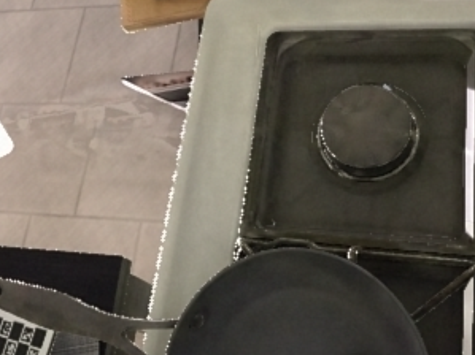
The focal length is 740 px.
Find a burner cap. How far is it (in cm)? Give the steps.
Position in the image: (351, 137)
Edges: (321, 126), (411, 126)
Span in pixels = 411 - 321 = 90 px
Real span ~ 8.3 cm
Depth = focal length * real span / span in pixels = 740 * 8.3 / 90 = 68.2 cm
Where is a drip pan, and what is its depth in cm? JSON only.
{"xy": [277, 189], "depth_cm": 72.5}
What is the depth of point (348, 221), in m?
0.69
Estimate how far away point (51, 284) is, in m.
0.92
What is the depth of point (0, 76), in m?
2.08
